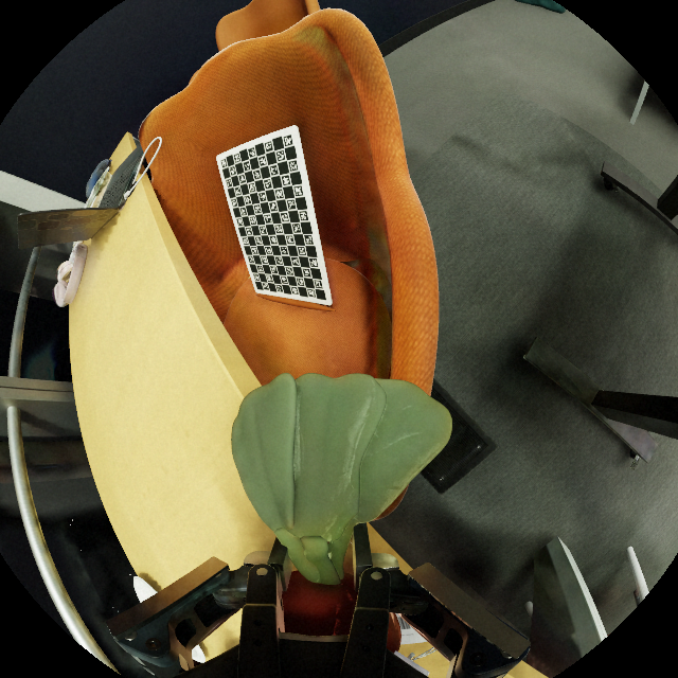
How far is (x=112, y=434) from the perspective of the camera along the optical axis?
272mm

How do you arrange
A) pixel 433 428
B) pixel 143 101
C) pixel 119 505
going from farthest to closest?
pixel 143 101 > pixel 119 505 > pixel 433 428

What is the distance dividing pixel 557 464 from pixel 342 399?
35.21 inches

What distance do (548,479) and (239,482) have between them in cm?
91.3

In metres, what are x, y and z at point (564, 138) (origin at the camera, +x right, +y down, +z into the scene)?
(0.937, -0.835, 0.652)

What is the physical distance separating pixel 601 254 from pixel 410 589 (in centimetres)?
107.6

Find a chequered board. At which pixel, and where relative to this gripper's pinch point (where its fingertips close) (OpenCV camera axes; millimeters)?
(257, 188), offset (-126, -357, 270)

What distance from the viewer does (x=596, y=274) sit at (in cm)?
60.8

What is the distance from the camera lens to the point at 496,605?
1.843 feet

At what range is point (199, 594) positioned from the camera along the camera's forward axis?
2.43 inches

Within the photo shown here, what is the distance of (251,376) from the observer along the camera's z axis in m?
0.197

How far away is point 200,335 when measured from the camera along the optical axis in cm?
19.6

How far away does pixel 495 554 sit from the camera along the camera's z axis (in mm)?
627

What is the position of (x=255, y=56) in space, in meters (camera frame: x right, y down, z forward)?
(-0.108, -0.368, 0.212)

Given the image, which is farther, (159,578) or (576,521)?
(576,521)

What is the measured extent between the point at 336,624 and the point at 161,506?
0.771 feet

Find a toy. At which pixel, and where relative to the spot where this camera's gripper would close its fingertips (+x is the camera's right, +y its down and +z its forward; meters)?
[372,432], offset (0.025, -0.061, 0.002)

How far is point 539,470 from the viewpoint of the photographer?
62.8cm

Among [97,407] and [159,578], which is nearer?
[159,578]
